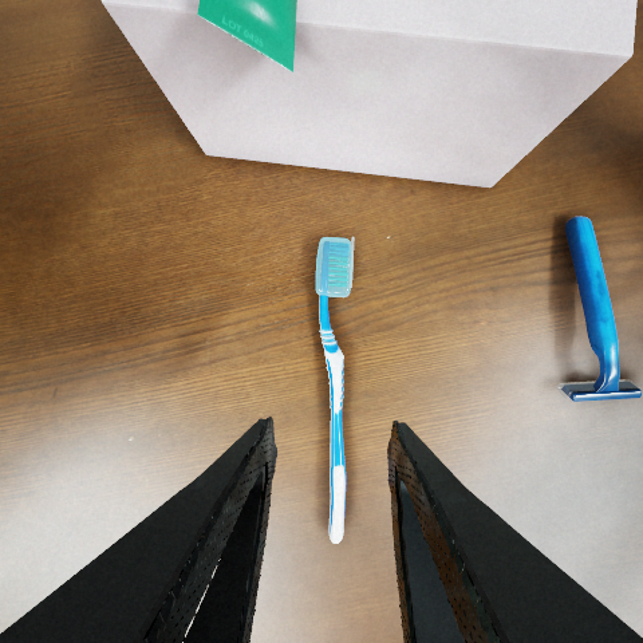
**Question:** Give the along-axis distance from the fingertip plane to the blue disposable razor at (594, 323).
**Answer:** approximately 9.4 cm

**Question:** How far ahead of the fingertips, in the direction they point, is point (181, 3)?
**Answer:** approximately 7.3 cm

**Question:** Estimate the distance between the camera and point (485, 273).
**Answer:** approximately 19.4 cm

